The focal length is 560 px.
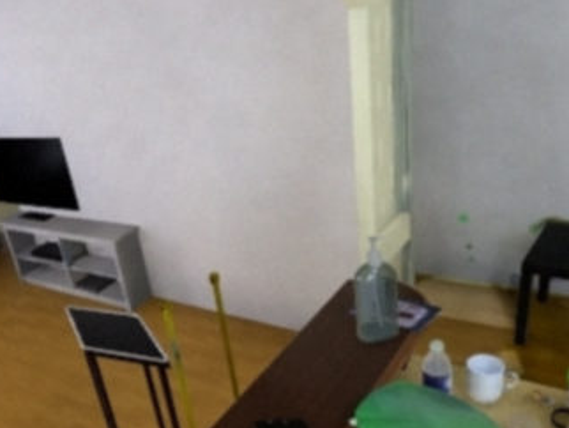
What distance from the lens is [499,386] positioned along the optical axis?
139.8 cm

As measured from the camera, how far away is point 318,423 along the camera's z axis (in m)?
1.168

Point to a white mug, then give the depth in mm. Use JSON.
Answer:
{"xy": [483, 365], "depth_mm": 1458}

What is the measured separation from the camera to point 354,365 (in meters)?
1.345

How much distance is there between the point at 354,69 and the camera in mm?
1468

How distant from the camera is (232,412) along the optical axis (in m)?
1.212

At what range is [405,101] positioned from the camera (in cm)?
170.5
